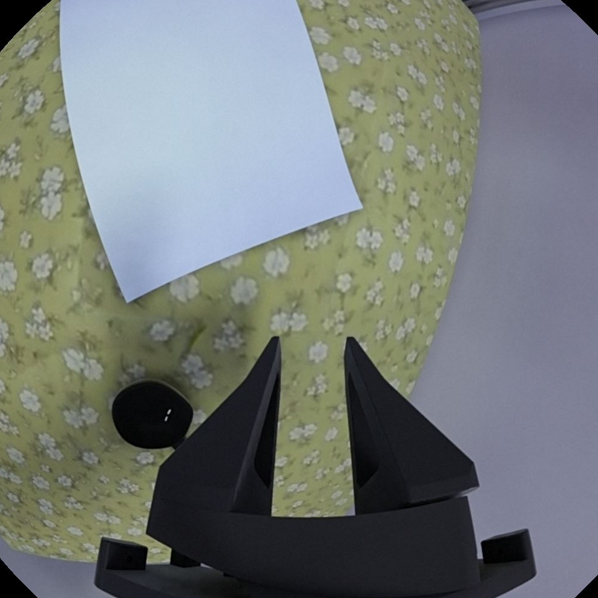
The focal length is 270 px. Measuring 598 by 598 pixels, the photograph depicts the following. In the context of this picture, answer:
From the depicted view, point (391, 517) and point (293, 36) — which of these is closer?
point (391, 517)

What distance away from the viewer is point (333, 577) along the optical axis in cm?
3.2

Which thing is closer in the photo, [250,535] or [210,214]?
[250,535]

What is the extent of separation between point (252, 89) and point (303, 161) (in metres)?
0.076

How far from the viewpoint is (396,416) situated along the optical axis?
0.065 meters

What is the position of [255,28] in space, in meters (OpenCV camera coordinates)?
(-0.039, -0.228, 0.148)

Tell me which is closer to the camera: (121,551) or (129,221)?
(121,551)

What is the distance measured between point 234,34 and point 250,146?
109 millimetres

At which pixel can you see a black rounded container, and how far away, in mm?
[157,411], 203 mm

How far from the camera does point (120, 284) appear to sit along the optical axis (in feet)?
0.543

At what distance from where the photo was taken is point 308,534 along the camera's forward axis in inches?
1.52

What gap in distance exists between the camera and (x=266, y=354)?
0.099m

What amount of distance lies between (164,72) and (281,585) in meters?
0.262

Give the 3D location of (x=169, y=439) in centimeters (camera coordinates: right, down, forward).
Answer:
(-11.6, 12.4, 20.3)

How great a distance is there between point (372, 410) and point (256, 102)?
21.9 cm

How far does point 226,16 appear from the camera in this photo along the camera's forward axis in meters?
0.134

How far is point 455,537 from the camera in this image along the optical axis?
0.033m

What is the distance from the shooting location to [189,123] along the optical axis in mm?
159
